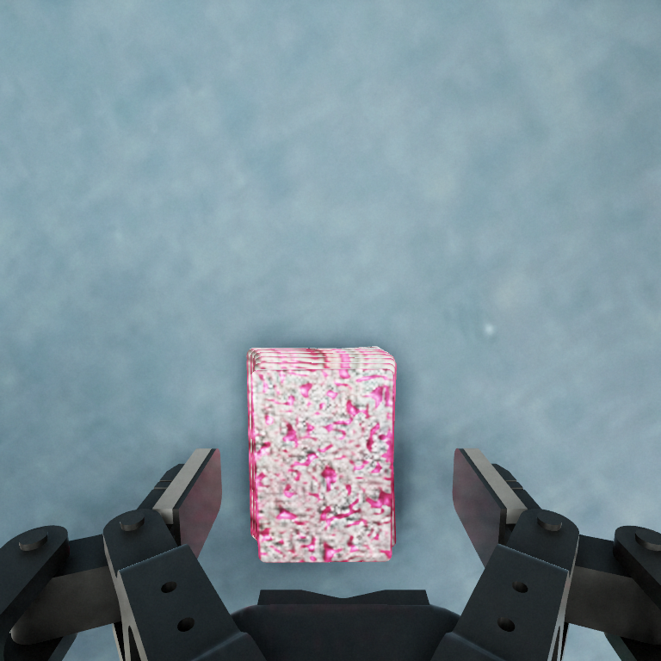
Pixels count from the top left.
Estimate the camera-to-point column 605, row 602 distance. 86 mm.
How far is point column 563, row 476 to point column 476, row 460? 95 mm.
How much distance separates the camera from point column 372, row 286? 177 mm.
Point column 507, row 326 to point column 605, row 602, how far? 112 mm.
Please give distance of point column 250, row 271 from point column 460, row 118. 107 mm.
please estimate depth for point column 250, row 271 176 mm.
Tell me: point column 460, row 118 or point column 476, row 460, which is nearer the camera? Point column 476, row 460.
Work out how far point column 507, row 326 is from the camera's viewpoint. 180 mm.
